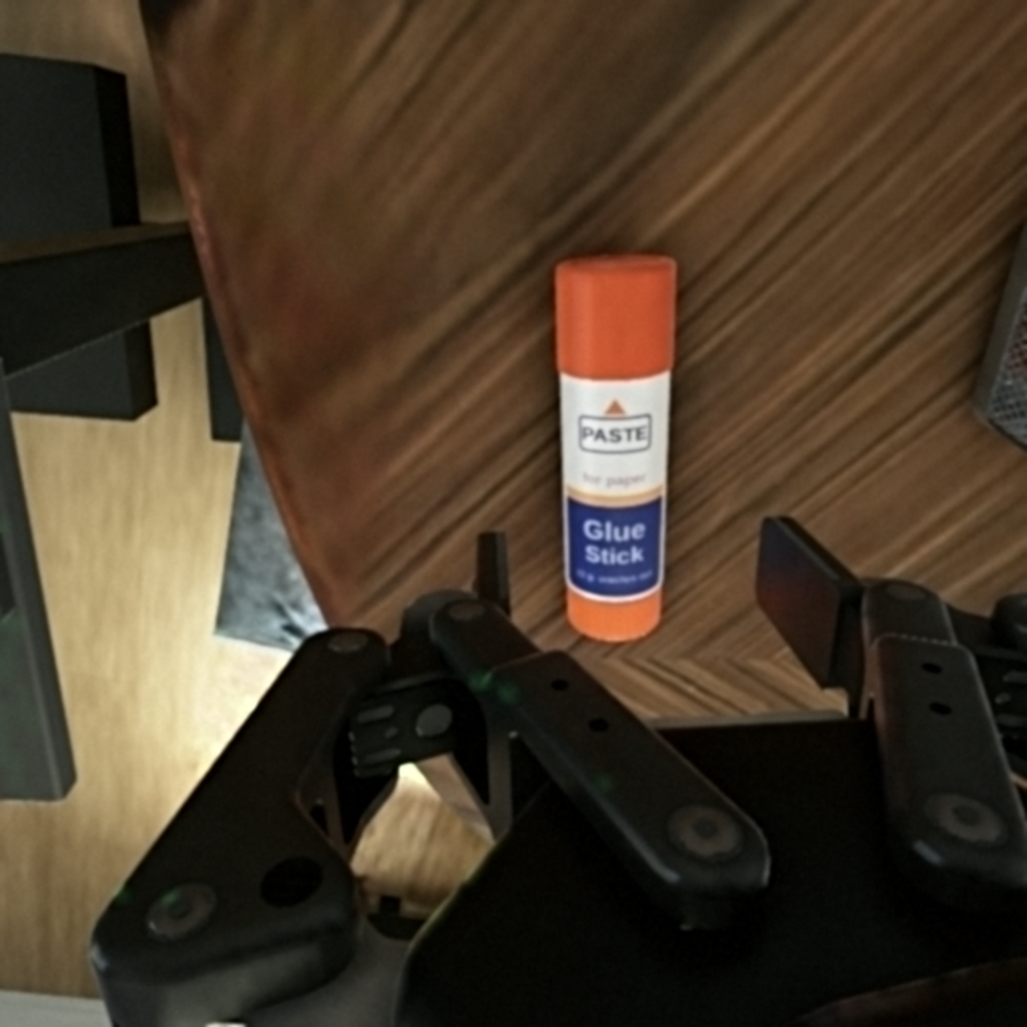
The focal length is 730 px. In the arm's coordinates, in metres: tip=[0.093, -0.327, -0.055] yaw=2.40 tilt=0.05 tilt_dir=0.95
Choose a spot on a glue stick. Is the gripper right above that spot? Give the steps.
Glue stick: pixel (607, 474)
Where the gripper would land: (617, 526)
Offset right in the picture ≈ -0.003 m
Offset up in the picture ≈ 0.014 m
Picture right, in the arm's axes = (cos(yaw), sin(yaw)) = (cos(2.40), sin(2.40)) = (-0.737, 0.675)
Picture up, in the arm's axes = (-sin(yaw), cos(yaw)) = (-0.675, -0.737)
Move = offset right × picture right + offset up × picture up = -0.003 × (-0.737, 0.675) + 0.014 × (-0.675, -0.737) = (-0.007, -0.012) m
Goal = tip + move = (0.093, -0.327) + (-0.007, -0.012) = (0.086, -0.339) m
Distance to move = √((-0.007)² + (-0.012)²) = 0.014 m
Lined up (within 0.02 m)? 0.014 < 0.02, so yes
